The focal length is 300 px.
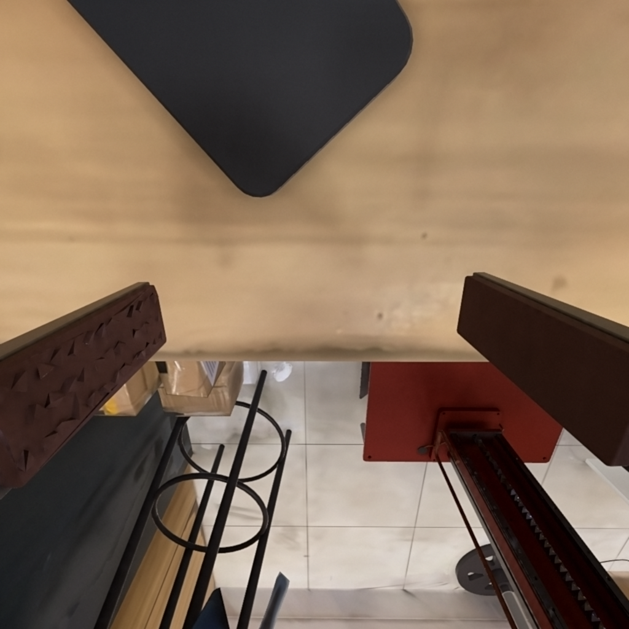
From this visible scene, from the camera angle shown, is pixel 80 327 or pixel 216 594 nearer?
pixel 80 327

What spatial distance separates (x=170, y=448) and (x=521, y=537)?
2.916 ft

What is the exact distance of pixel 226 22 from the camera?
10.7 cm

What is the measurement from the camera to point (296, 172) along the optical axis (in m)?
0.13

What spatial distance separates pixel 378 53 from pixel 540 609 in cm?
74.2

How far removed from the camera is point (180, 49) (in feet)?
0.36

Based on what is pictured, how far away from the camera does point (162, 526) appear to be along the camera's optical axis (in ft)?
2.69

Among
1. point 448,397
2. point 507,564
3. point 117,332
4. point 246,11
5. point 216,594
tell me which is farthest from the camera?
point 448,397

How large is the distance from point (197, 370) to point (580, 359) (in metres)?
0.66

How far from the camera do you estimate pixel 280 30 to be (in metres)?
0.11

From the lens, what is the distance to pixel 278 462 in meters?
1.04

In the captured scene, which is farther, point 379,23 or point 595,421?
point 379,23

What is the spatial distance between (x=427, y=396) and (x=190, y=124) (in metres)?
0.84

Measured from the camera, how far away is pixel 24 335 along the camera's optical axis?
0.06m

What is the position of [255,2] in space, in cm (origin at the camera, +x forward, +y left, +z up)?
(10.5, 2.1, 11.0)

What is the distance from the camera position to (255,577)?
0.73m

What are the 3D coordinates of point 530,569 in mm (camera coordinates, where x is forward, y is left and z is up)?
(507, -366, -432)
